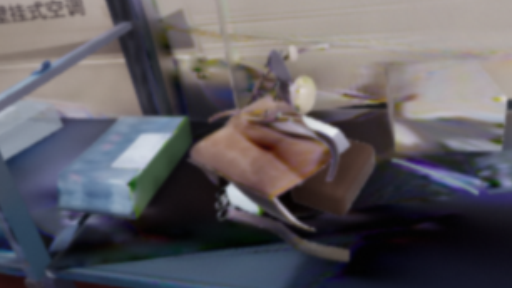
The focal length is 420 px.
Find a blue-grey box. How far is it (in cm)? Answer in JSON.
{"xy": [122, 185], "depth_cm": 64.8}
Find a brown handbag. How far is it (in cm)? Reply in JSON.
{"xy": [288, 158], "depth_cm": 58.3}
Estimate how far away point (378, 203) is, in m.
0.63
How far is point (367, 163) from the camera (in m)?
0.66
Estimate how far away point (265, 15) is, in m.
0.80
